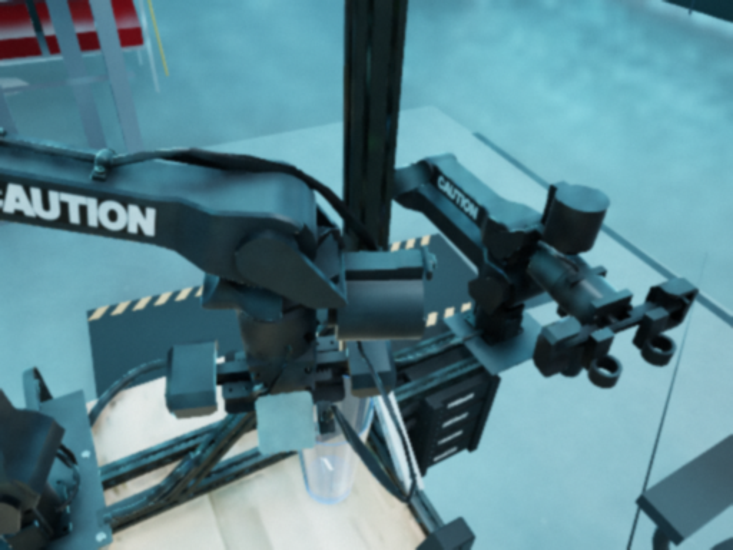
point (596, 367) z distance from camera (centimetres): 55.7
point (713, 494) z distance from camera (centimetres): 76.5
point (702, 365) z distance from camera (centimetres): 189.0
point (13, 410) z distance from camera (centimetres): 45.9
